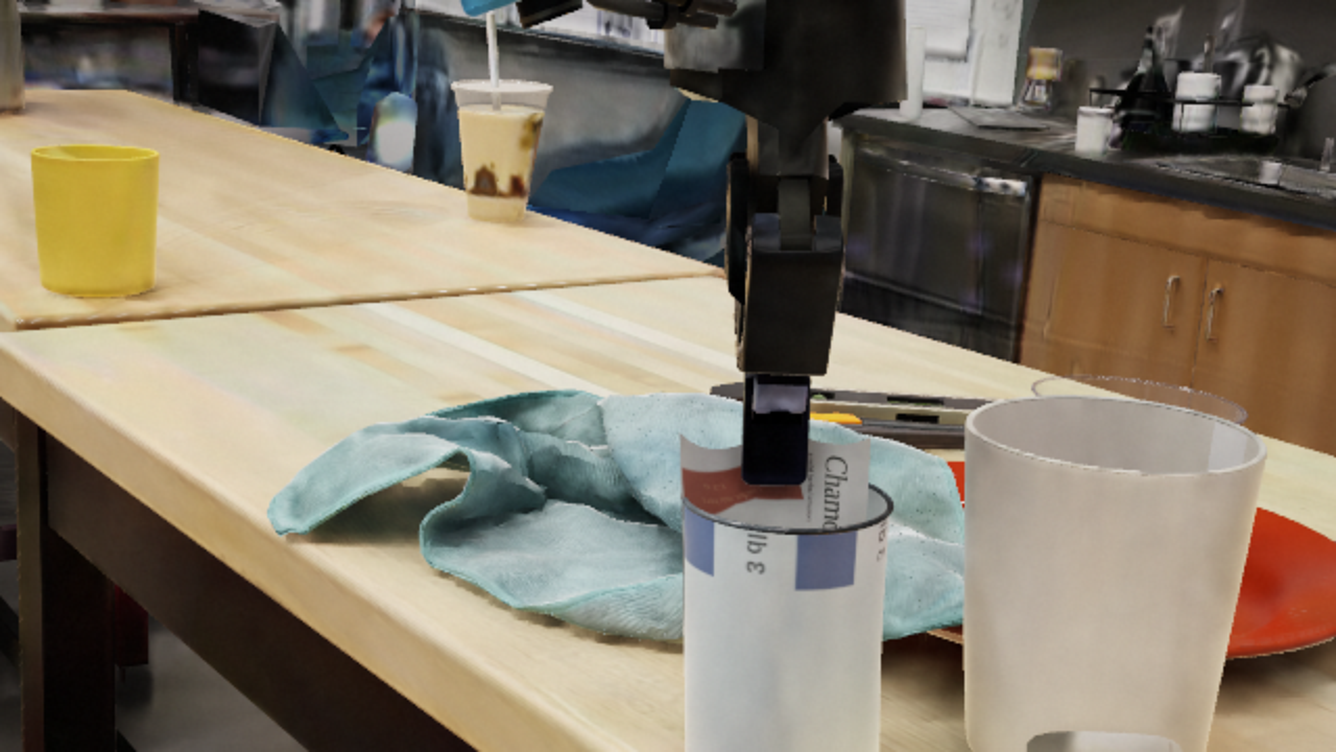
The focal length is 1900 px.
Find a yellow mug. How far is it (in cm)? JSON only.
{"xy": [115, 209], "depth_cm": 134.4}
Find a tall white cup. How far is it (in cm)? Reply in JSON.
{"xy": [1105, 642], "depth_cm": 60.7}
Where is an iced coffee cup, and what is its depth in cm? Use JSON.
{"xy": [502, 182], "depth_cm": 177.1}
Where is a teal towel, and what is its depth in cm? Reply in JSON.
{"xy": [539, 498], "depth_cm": 90.4}
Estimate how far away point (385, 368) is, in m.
1.189
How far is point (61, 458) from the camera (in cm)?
118.8
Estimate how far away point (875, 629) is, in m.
0.621
